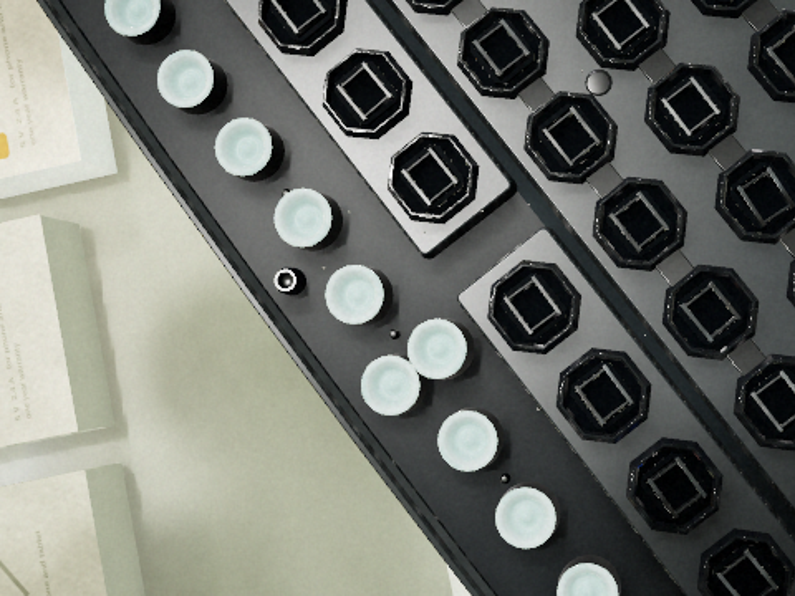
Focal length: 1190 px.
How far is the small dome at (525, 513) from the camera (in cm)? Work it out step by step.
Physical span ~ 1.0 cm
Edge pixels: (525, 486), (525, 547)
Apparent span = 547 - 486 = 61 px
Depth = focal length * physical span / apparent span = 1190 * 1.0 / 61 = 19.5 cm
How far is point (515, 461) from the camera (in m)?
0.202
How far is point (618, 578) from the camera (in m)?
0.199
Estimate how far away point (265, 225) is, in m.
0.207
